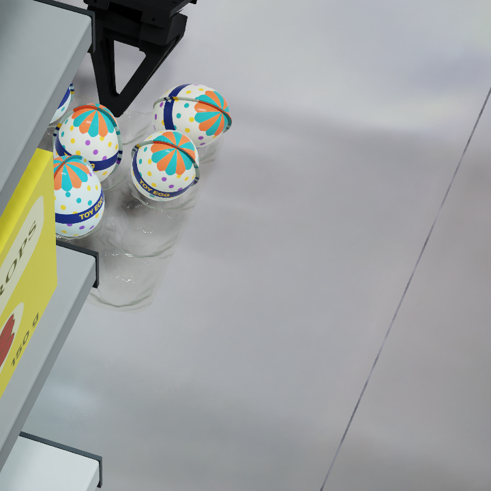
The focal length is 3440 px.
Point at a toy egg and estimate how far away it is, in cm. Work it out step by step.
Position in the image: (201, 126)
Endpoints: (157, 99), (229, 128)
Apparent span = sqrt((229 - 157)^2 + (128 - 99)^2) = 78 px
True span ≈ 5.7 cm
Distance from the camera = focal length * true span / apparent span = 3440 * 5.7 / 78 = 251.4 cm
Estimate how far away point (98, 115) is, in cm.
247.6
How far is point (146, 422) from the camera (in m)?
2.489
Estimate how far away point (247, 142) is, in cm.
265.3
